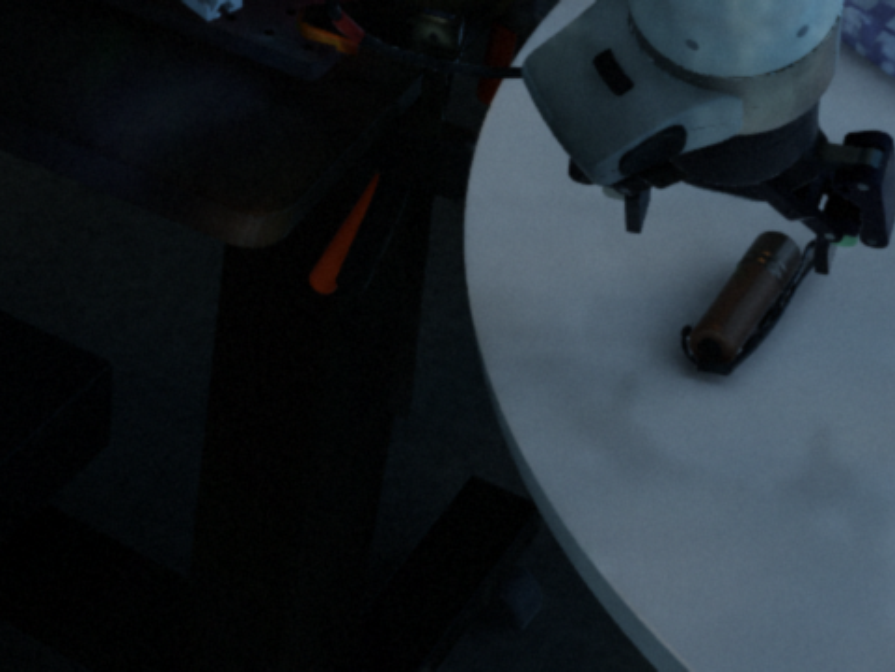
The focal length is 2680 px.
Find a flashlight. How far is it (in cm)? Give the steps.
Position in the image: (744, 310)
Edges: (727, 281), (777, 322)
Size in pixels = √((777 - 727)² + (322 - 281)²) = 65 px
Real size ≈ 3.3 cm
Distance = focal length × real size / size in pixels = 2680 × 3.3 / 65 = 136.1 cm
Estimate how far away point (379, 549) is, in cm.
226.7
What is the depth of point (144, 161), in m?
1.415
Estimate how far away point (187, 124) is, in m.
1.444
